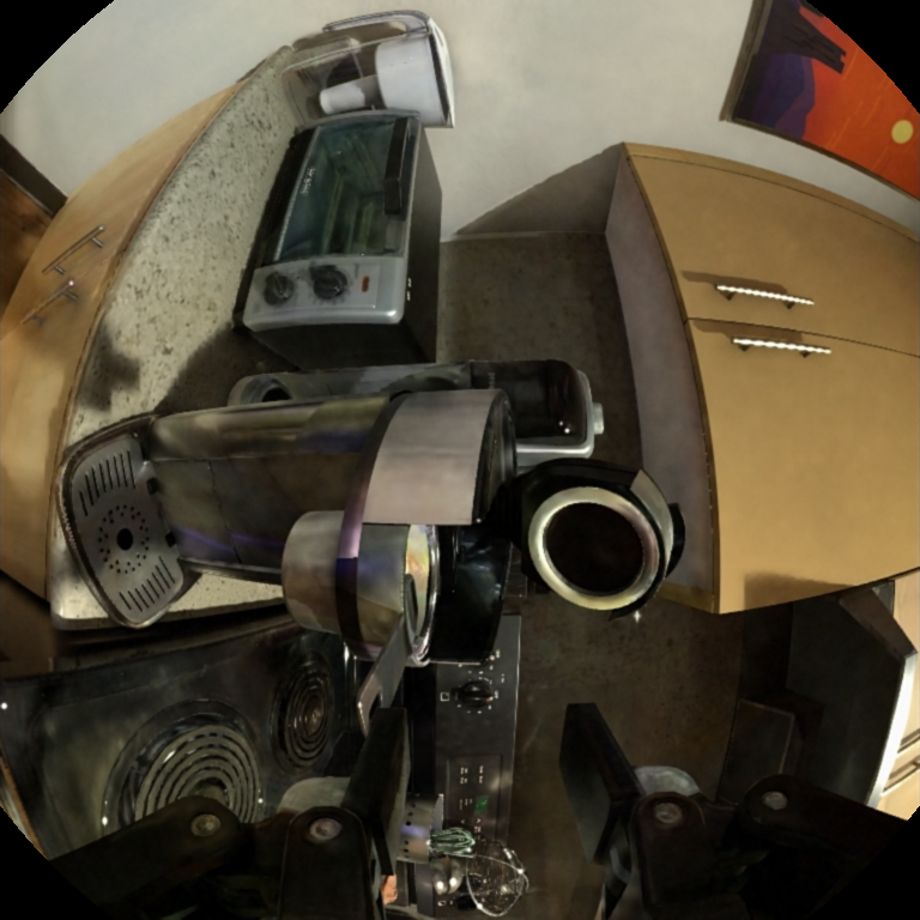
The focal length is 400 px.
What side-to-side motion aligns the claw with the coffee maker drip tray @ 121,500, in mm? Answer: left by 280
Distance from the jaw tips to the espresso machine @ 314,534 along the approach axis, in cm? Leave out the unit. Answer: 10.1
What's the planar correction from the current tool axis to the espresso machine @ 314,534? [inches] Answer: left by 3.1, then up by 1.5
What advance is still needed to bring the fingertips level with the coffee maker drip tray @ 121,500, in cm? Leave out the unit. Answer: 15.3
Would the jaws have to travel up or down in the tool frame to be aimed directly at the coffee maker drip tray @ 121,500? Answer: up
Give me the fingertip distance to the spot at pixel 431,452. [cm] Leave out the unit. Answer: 13.1
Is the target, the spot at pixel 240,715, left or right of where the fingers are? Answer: left
